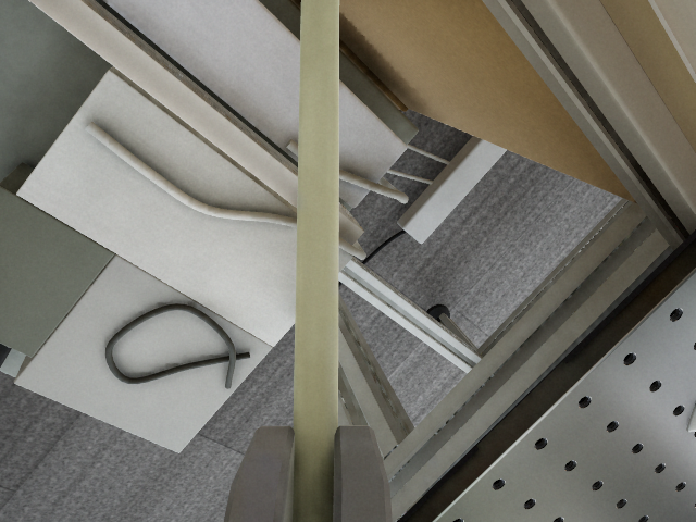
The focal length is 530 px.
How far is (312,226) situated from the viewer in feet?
0.33

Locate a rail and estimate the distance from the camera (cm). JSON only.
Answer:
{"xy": [206, 108], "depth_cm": 40.5}

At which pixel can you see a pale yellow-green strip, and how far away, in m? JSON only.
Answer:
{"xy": [325, 121], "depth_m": 0.105}

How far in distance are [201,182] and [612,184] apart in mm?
298

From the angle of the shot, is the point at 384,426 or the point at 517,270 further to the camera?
the point at 517,270

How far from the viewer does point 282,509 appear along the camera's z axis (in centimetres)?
8.0

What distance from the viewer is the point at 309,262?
0.326 ft

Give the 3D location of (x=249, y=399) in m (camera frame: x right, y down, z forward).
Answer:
(-0.215, 0.303, 1.153)

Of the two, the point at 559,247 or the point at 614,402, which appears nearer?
the point at 614,402

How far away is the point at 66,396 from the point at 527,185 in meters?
0.95

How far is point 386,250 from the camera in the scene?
1.09 metres

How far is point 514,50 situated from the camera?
0.24 meters

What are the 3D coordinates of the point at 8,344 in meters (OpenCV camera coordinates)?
(-0.283, 0.069, 0.439)

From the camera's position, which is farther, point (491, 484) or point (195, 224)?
point (195, 224)

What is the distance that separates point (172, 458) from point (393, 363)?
0.53 meters

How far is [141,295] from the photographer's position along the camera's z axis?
45.4 centimetres

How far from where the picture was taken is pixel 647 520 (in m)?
0.27

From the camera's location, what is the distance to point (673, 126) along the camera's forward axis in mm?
190

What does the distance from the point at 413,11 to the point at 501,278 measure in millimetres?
983
